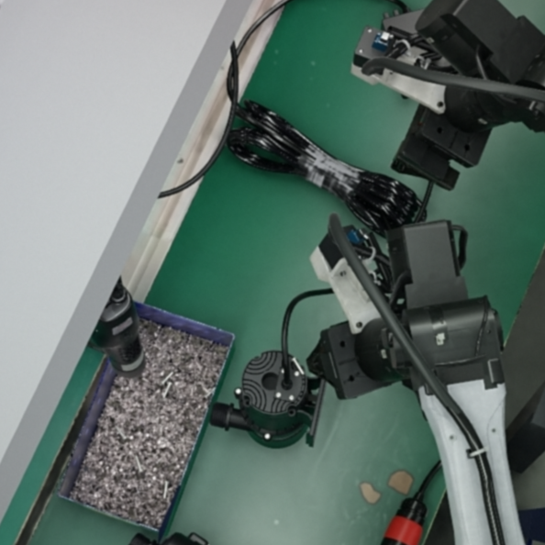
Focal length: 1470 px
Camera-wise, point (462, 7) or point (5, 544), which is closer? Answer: point (462, 7)
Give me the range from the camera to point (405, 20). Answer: 1.72 m
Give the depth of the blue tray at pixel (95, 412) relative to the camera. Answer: 1.59 m
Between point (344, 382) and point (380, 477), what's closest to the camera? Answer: point (344, 382)
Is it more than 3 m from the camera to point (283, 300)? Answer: nope
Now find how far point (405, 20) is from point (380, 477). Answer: 0.53 m
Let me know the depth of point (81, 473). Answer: 1.59 m
